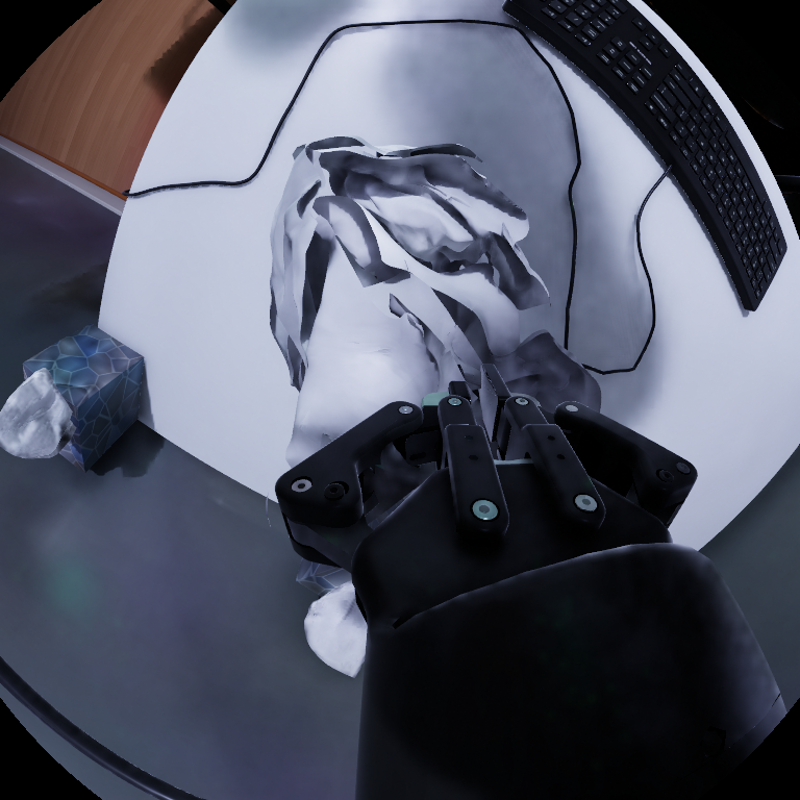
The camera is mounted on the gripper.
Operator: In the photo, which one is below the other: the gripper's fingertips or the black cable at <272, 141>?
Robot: the gripper's fingertips
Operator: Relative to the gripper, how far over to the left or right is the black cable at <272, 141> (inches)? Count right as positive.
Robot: -5.8
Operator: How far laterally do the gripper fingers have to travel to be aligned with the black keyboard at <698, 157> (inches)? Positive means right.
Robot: +10.4
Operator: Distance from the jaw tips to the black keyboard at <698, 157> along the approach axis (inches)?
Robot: 5.3
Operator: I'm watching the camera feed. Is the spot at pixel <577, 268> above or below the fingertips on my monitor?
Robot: above
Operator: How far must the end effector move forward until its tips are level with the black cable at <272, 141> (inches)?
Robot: 6.0
